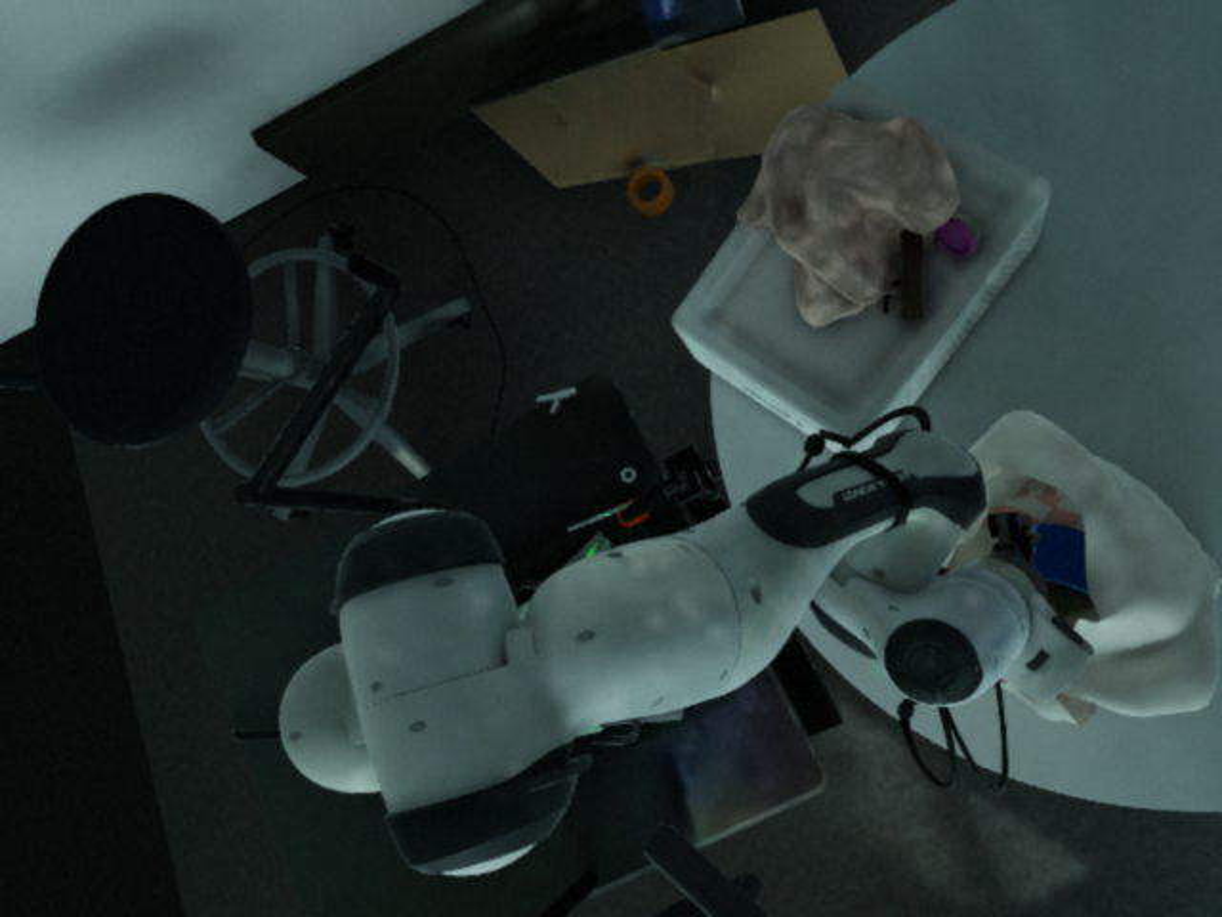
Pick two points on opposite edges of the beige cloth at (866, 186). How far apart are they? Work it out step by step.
Physical span: about 18.4 cm
Opposite edges: (779, 245), (935, 140)
Span in pixels = sqrt((935 - 779)^2 + (245 - 140)^2) = 188 px
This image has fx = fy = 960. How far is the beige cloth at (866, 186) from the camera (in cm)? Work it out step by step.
Distance from the camera = focal length * physical span / span in pixels = 960 * 18.4 / 188 = 94.0 cm
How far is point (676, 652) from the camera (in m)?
0.557
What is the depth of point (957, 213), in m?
1.040
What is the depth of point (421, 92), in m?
2.123
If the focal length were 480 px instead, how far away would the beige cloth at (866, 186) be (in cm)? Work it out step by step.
Distance from the camera = focal length * physical span / span in pixels = 480 * 18.4 / 188 = 47.0 cm
